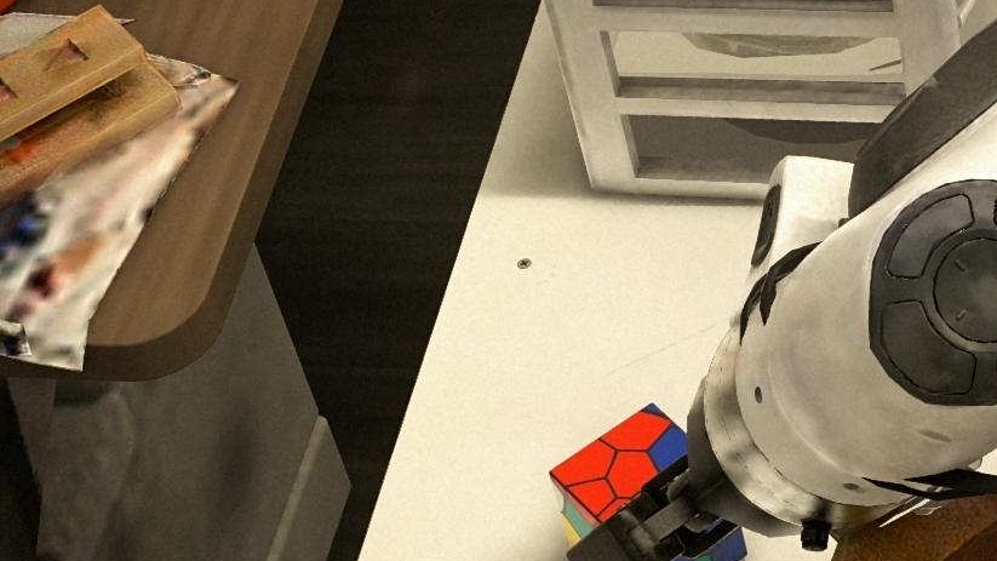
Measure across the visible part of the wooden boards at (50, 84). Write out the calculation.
Real size ≈ 7.7 cm
Edge pixels: (27, 43), (92, 158)
Size in the image = √((92 - 27)² + (158 - 43)²) = 132 px
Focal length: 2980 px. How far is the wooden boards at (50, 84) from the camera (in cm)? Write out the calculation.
Distance = focal length · real size / size in the image = 2980 · 7.7 / 132 = 173.8 cm
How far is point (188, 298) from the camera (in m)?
1.59
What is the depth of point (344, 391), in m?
2.61
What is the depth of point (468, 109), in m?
2.82
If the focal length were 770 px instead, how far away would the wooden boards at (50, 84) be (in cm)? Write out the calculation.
Distance = focal length · real size / size in the image = 770 · 7.7 / 132 = 44.9 cm
